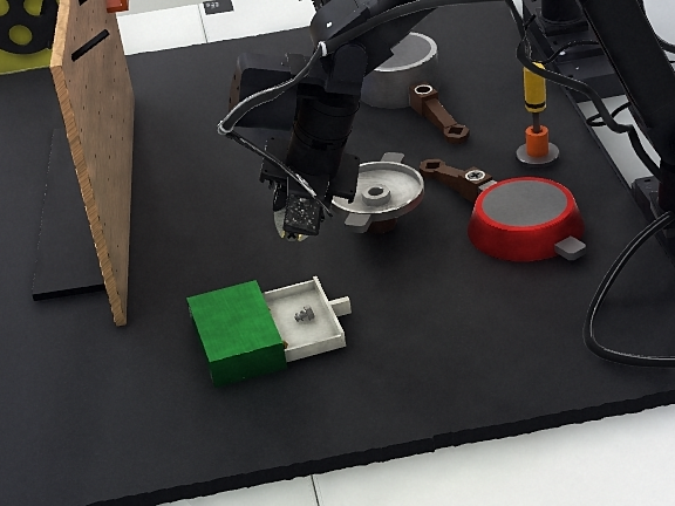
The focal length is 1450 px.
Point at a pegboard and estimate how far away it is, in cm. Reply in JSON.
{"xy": [97, 145], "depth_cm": 163.1}
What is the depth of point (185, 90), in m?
2.102
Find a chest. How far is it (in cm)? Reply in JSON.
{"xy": [243, 314], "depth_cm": 157.7}
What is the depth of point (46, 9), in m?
2.203
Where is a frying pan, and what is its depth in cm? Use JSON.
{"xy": [524, 220], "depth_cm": 167.7}
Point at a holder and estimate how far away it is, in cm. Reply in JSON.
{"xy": [534, 154], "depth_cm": 184.1}
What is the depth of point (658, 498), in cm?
137.0
